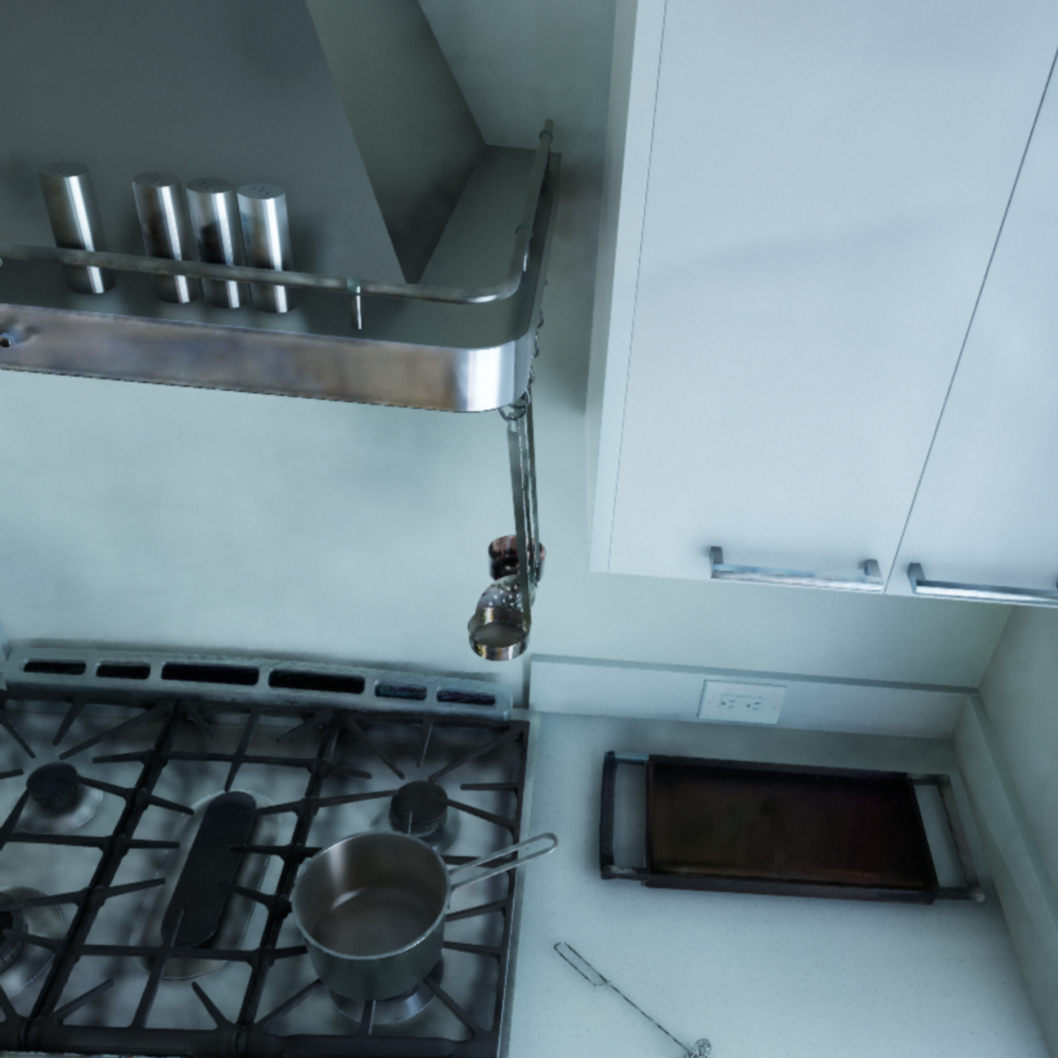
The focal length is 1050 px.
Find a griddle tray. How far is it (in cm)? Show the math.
Pixel: (864, 852)
Edges: (600, 817), (967, 843)
Apparent span = √((967 − 600)² + (843 − 817)²) = 368 px
Actual span ≈ 52.0 cm
Distance = focal length × actual span / apparent span = 1050 × 52.0 / 368 = 148.4 cm
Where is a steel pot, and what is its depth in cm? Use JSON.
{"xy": [391, 894], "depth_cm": 128.5}
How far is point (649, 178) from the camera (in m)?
0.824
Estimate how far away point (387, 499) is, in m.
1.389
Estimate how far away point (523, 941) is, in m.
1.314
